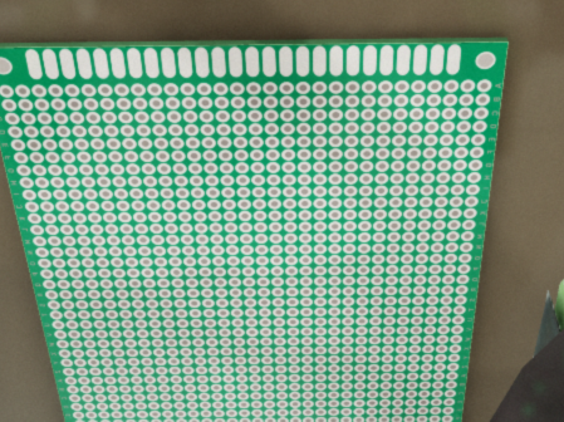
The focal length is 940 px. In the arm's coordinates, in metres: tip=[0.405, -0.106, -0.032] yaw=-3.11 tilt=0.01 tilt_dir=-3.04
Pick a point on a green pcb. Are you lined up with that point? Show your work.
Green pcb: pixel (137, 186)
Where the gripper would land: (256, 212)
Error right in the image ≈ -0.020 m
Error up in the image ≈ 0.006 m
Image right, in the arm's axes = (cos(yaw), sin(yaw)) = (cos(-3.11), sin(-3.11)) = (-1.000, -0.032)
Image up, in the arm's axes = (-sin(yaw), cos(yaw)) = (0.032, -1.000)
Move = error right * image right + error up * image up = -0.020 * (-1.000, -0.032) + 0.006 * (0.032, -1.000) = (0.020, -0.005) m
Goal = tip + move = (0.405, -0.106) + (0.020, -0.005) = (0.425, -0.111) m
Distance to move = sqrt(0.020^2 + (-0.005)^2) = 0.021 m
Lined up (within 0.02 m)? 0.021 >= 0.02, so no
